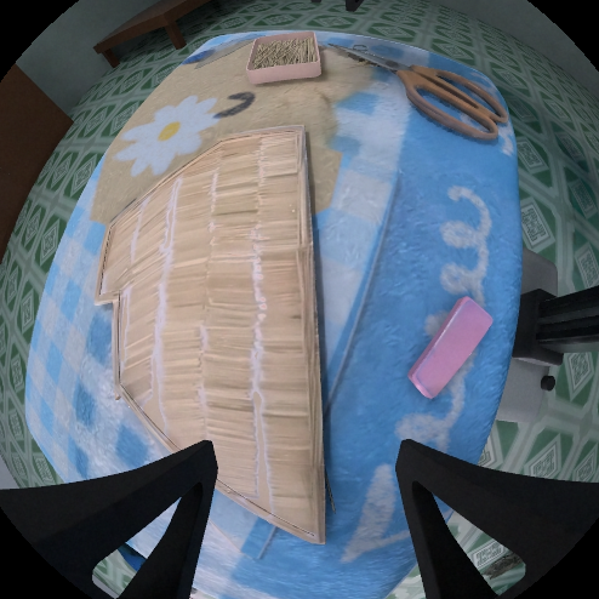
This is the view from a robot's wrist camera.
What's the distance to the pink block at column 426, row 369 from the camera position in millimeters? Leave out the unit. 133
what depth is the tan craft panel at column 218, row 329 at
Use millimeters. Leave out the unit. 154
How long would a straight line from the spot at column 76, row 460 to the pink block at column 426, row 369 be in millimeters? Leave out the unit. 330
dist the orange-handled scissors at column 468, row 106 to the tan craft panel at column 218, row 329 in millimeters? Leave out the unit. 306
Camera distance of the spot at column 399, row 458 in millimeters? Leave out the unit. 69
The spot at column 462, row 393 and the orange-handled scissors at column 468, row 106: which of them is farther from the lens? orange-handled scissors at column 468, row 106
